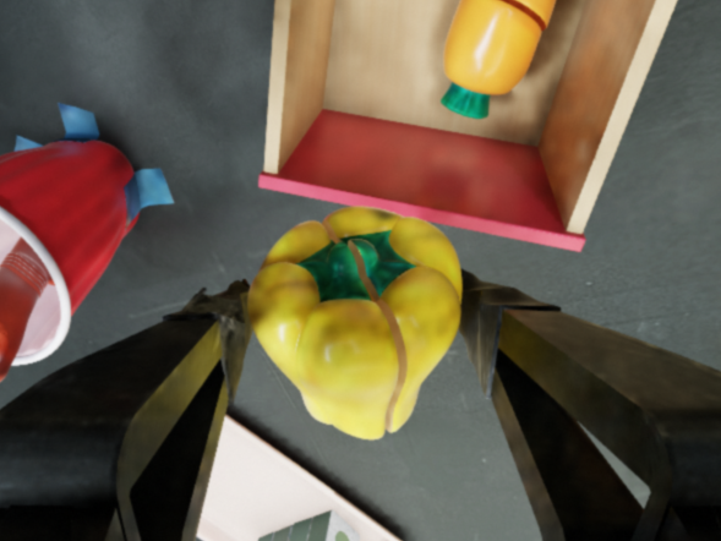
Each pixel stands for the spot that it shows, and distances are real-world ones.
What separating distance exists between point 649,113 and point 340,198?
161 mm

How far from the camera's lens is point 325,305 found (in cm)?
12.3

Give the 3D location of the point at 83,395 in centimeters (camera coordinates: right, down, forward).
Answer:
(-4.0, 1.8, 7.9)

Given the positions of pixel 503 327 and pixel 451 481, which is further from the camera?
pixel 451 481

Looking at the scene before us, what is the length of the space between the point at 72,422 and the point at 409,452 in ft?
1.209

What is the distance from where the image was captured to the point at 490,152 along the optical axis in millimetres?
251

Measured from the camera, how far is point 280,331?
0.124 metres

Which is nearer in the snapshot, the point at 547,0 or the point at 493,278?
the point at 547,0

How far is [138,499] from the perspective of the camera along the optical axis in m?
0.104

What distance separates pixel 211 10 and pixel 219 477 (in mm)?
368

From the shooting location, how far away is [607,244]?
1.003ft

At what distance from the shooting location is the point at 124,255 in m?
0.360

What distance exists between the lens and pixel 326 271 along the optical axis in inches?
5.19

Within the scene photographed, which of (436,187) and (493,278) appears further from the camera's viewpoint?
(493,278)

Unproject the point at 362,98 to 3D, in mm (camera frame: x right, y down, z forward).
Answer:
(0, -84, 264)

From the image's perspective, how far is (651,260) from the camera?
0.307m

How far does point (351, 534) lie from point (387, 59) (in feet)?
1.236
